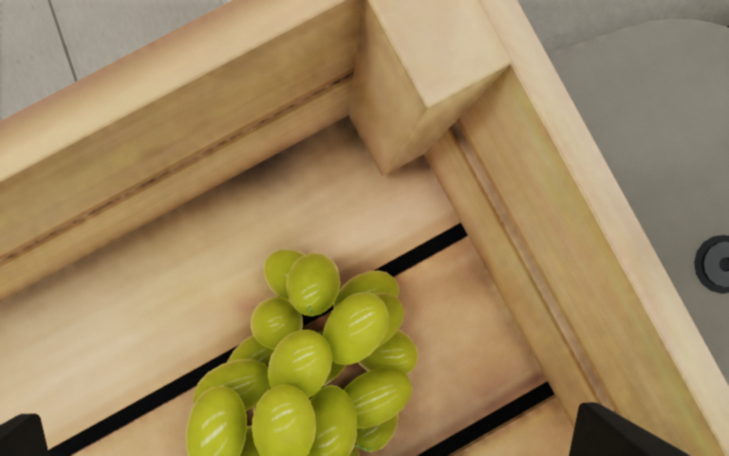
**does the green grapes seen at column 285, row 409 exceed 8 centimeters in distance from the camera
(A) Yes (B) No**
(A)

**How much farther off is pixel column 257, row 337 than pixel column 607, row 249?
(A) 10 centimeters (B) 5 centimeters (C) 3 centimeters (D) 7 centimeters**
(A)

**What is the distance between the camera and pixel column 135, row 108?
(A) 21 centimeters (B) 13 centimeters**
(B)

